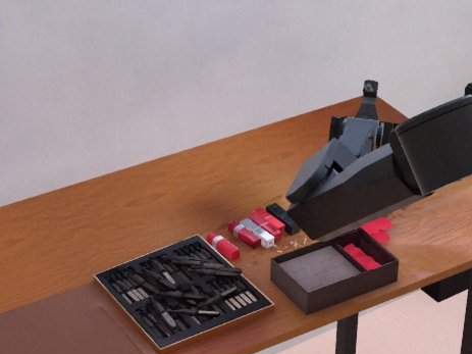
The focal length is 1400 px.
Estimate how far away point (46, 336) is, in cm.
235.5
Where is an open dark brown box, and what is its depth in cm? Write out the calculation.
Position in the image: (302, 297)
Edges: (280, 290), (387, 249)
Size in the image = √((387 − 280)² + (290 − 249)²) = 115 px
Actual size ≈ 20.9 cm
Depth = focal length × actual size ÷ size in the image = 1400 × 20.9 ÷ 115 = 254.4 cm
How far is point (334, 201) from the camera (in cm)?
215.8
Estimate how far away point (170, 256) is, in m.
2.52
